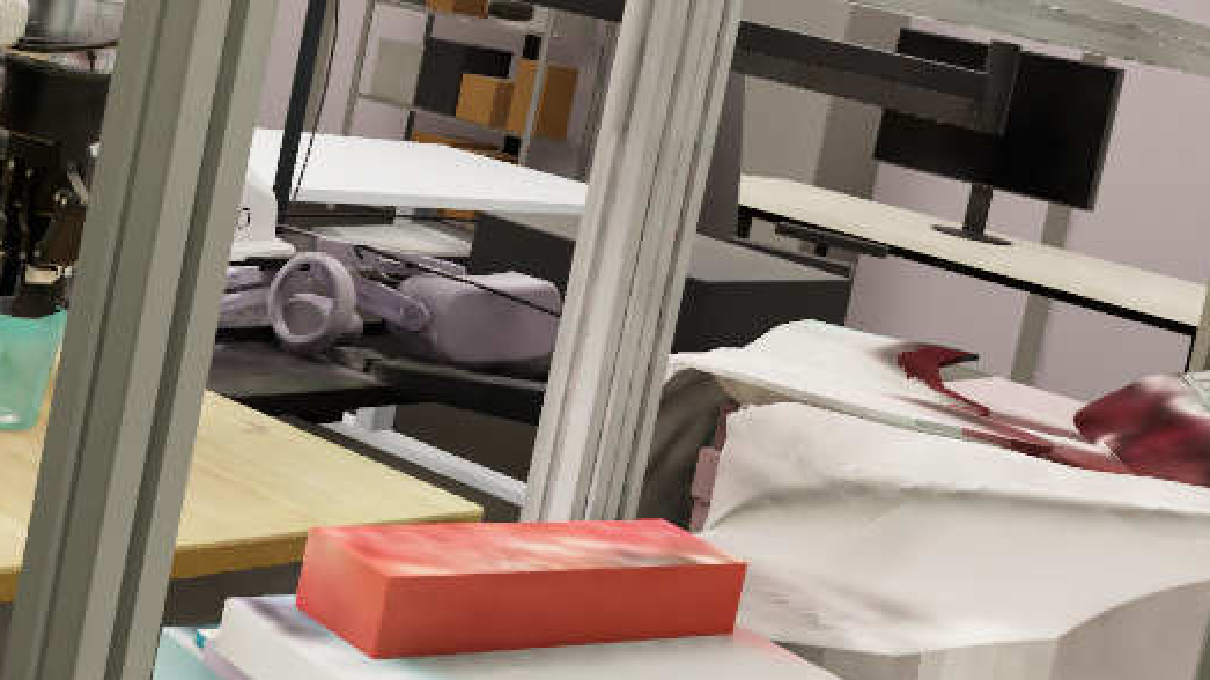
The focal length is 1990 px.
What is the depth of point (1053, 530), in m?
1.236
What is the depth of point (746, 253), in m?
2.632
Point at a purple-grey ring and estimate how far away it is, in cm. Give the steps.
Location: (304, 329)
Edge pixels: (300, 254), (322, 348)
Size in pixels = √((322 − 300)² + (348 − 254)²) = 97 px
Real size ≈ 9.3 cm
Depth = focal length × real size / size in pixels = 1990 × 9.3 / 97 = 190.8 cm
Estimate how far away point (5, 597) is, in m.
1.103
